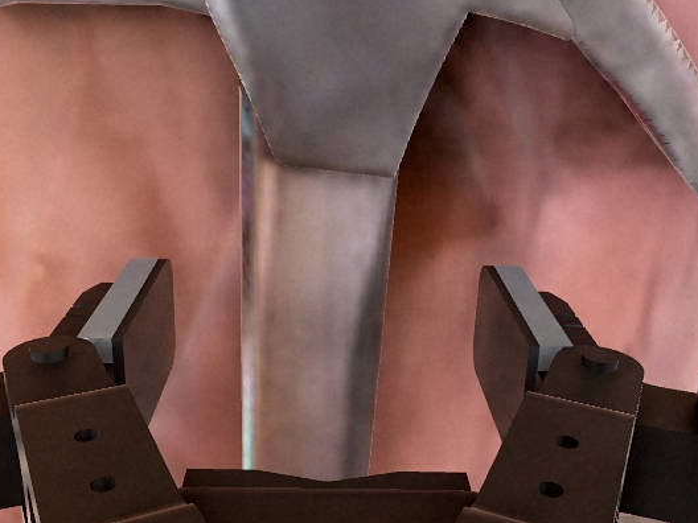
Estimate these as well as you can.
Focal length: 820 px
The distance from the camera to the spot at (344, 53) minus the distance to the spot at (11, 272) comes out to -4.7 centimetres.
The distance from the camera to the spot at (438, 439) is 20.6 centimetres.
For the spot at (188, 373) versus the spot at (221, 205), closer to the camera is the spot at (221, 205).
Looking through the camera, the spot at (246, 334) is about 15.9 centimetres away.
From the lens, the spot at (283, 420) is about 16.9 centimetres away.
